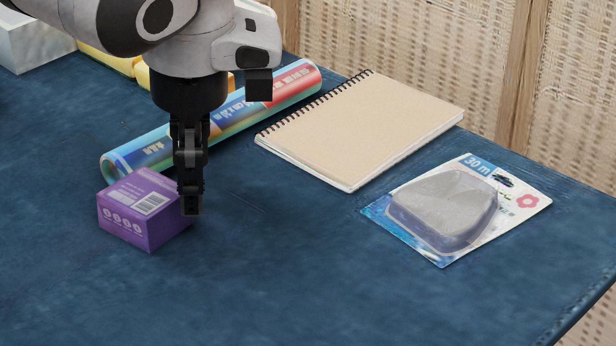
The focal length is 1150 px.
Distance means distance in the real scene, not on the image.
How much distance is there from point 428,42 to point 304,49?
0.289 meters

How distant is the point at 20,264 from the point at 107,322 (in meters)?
0.128

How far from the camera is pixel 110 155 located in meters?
1.229

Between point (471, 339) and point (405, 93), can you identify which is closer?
point (471, 339)

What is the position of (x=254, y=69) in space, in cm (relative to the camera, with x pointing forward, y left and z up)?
(107.0, 5.0, 9.6)

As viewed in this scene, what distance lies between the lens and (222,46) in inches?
41.00

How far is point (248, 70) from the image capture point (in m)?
1.068

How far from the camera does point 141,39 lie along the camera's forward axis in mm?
944

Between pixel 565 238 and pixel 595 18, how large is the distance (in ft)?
1.602

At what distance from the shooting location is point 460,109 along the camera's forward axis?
1.372 metres

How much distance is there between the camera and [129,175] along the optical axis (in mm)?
1202

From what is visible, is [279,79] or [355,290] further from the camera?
[279,79]

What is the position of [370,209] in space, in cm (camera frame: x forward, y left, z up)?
(123.0, -6.7, -3.9)

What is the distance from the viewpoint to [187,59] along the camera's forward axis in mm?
1039

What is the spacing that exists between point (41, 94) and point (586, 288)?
0.694 meters

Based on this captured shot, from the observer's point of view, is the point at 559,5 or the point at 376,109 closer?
the point at 376,109

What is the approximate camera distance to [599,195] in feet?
4.131
